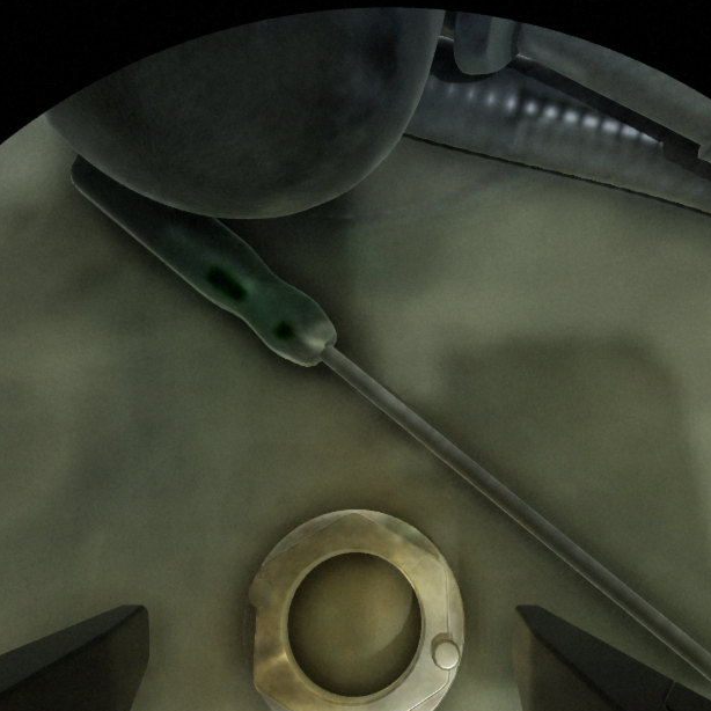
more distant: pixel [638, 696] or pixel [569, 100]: pixel [569, 100]
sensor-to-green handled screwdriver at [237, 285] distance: 15.2 centimetres
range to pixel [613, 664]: 8.1 centimetres
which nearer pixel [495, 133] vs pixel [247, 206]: pixel [247, 206]
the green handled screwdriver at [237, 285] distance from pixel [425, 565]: 7.5 centimetres
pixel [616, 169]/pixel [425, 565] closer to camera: pixel [425, 565]
